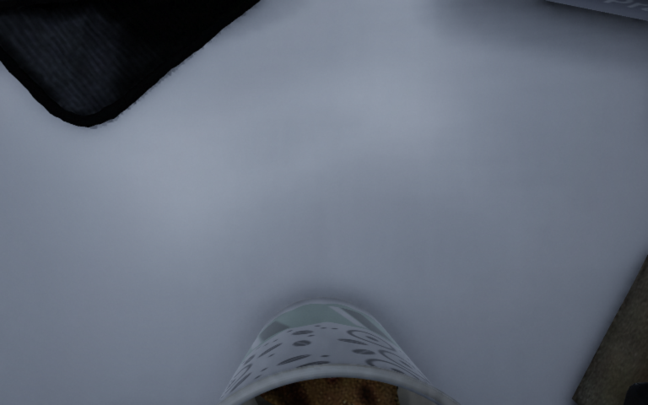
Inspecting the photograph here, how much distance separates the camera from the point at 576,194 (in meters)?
0.27

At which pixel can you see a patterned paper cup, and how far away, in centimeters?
(306, 338), 19.9 centimeters

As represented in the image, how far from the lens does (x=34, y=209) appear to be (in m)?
0.26

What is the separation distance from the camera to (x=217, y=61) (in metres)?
0.26

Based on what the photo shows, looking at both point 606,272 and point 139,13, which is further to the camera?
point 606,272

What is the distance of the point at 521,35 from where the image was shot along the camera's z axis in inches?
10.27

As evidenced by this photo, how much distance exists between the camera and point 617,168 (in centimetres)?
26.9

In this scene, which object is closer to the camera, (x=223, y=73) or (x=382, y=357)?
(x=382, y=357)

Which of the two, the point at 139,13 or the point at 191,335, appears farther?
the point at 191,335

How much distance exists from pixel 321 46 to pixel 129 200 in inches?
3.64

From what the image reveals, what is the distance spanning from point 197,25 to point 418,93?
8.5 centimetres

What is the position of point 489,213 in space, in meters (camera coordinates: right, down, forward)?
(0.064, 0.004, 0.270)

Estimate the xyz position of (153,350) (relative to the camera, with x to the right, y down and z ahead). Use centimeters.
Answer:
(-6.7, 5.8, 27.2)

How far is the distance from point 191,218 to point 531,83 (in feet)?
0.46

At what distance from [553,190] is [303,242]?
0.325ft

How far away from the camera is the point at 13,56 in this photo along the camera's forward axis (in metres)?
0.25

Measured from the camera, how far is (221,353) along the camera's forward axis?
10.77 inches

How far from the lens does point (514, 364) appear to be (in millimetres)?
279
